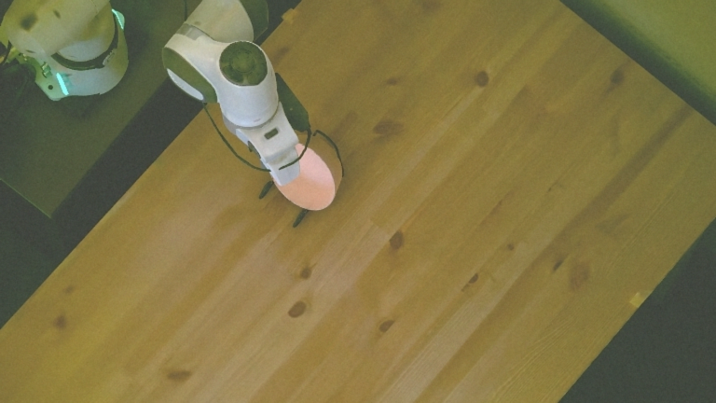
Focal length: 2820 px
Is it more than 4 meters from the camera to the surface at 709,382? Return JSON. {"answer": true}
Is it more than 7.8 meters from the camera to the surface at 498,312? Return JSON. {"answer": false}
Is it more than 10 meters from the camera to the surface at 100,88? Return JSON. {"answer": false}
Is it more than 6 meters from the camera to the surface at 550,228? Return JSON. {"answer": false}
